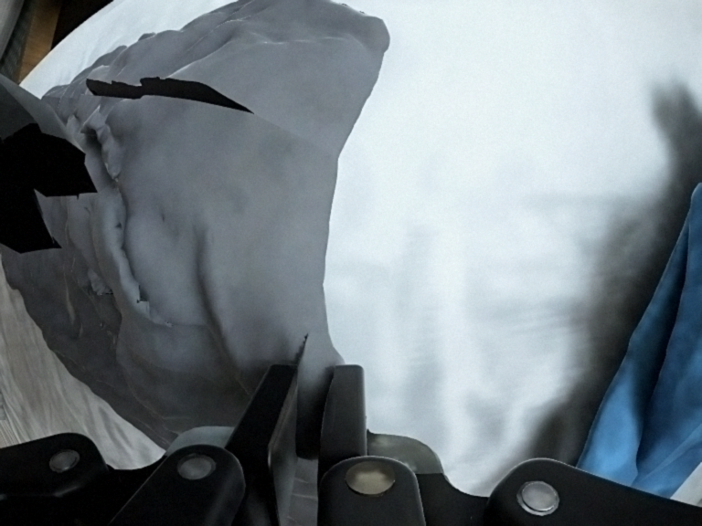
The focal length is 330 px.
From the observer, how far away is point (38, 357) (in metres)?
0.242

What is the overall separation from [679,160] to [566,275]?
111 millimetres

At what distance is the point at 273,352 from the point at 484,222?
0.365 feet

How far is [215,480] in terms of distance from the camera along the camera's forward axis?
30mm

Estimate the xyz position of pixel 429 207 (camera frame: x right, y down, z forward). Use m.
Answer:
(0.036, -0.026, 0.147)

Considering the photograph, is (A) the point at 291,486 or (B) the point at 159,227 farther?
(B) the point at 159,227

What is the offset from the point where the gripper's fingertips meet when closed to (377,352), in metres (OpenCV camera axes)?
(0.022, 0.010, 0.080)

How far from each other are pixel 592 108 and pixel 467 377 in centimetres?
15.7

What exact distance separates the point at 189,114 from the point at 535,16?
0.180 meters

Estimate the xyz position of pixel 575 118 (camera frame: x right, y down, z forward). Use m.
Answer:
(0.114, -0.074, 0.127)

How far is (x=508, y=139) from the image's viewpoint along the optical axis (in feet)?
0.446

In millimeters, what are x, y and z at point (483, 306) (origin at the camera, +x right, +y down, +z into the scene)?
(63, 21, 145)

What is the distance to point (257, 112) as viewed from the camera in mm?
81

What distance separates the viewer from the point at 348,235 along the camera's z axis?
0.511 feet

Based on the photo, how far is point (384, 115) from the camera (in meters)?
0.146

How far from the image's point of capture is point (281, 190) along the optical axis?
0.285ft

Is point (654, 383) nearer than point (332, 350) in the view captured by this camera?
No

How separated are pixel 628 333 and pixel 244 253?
0.627 ft

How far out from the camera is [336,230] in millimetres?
157

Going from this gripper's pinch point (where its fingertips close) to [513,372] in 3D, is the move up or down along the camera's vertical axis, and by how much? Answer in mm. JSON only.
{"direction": "down", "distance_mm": 21}

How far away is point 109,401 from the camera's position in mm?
188

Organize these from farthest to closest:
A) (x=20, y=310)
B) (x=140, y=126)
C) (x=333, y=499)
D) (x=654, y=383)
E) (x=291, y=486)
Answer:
(x=20, y=310) > (x=654, y=383) > (x=140, y=126) > (x=291, y=486) > (x=333, y=499)

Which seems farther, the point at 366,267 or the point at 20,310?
the point at 20,310

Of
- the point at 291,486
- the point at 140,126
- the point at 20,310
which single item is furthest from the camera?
the point at 20,310

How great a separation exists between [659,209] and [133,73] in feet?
0.861

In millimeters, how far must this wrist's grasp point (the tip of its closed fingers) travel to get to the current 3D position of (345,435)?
34

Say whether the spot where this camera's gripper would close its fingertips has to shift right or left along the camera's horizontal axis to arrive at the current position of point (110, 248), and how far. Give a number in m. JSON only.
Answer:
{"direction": "left", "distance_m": 0.067}
